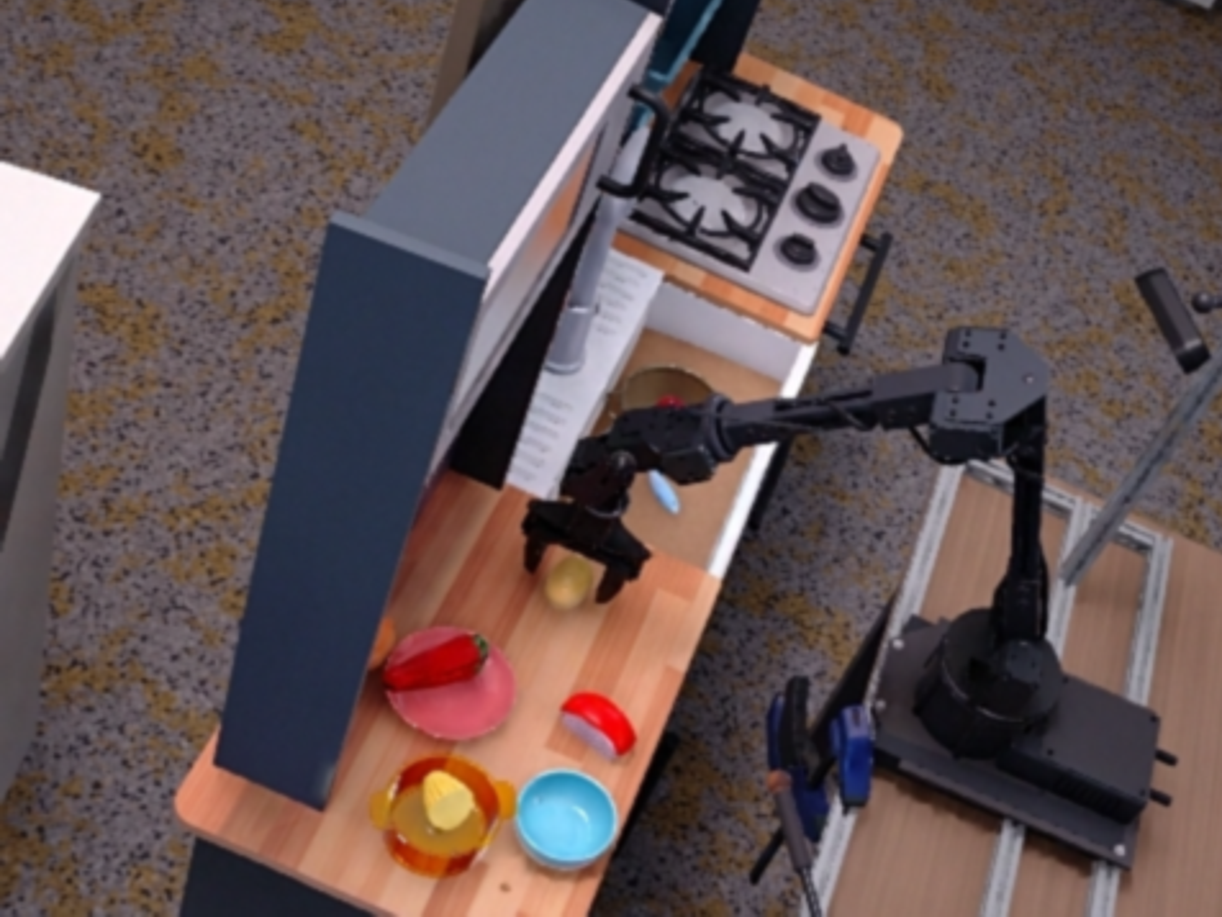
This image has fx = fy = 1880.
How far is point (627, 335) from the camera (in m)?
1.714
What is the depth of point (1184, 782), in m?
1.581
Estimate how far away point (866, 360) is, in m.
2.604
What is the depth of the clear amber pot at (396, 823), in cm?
126.8
